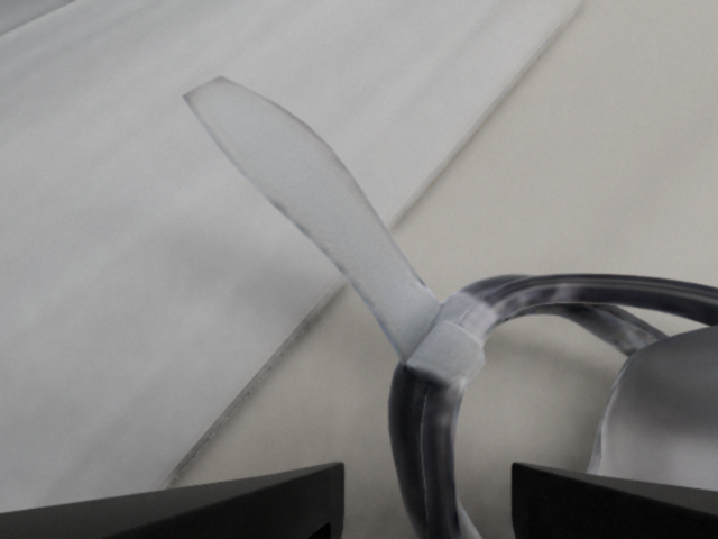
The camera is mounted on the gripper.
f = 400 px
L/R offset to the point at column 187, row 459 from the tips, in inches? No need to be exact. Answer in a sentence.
The lateral move that lines the hand up with the point at column 187, row 459 is 4 inches left.
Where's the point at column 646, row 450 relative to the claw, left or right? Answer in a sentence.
For alignment with the point at column 646, row 450, the direction of travel is right.
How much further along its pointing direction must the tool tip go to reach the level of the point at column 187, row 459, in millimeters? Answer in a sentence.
In the gripper's forward direction, the gap from the tips to the point at column 187, row 459 measures 85 millimeters.
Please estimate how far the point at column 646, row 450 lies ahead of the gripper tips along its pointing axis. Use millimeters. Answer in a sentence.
The forward distance from the fingertips along the gripper's pointing direction to the point at column 646, row 450 is 6 millimeters.
